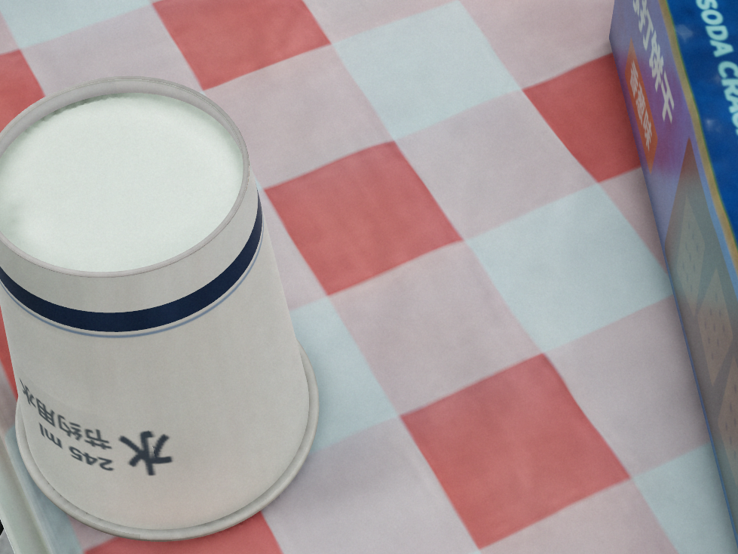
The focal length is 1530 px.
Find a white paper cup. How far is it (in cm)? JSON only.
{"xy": [179, 291], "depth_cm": 29.2}
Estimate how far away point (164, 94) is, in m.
0.316
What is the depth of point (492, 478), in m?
0.358
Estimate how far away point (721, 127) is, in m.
0.354
